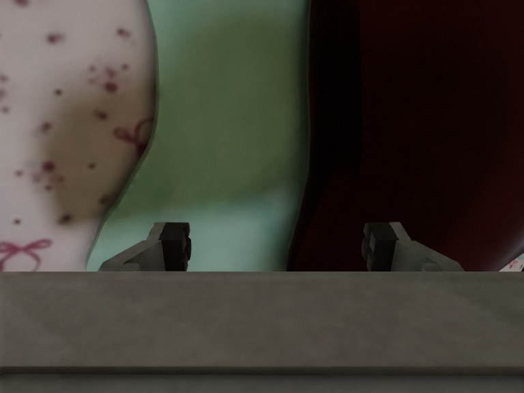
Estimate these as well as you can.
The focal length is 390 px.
Operator: what sideways move puts the gripper in line with pixel (99, 185)?
Robot: 8.7 cm to the left.
Operator: what sideways move puts the gripper in line with pixel (100, 223)?
Robot: 8.9 cm to the left.
Operator: what sideways move puts the gripper in line with pixel (351, 28)?
Robot: 3.1 cm to the right.
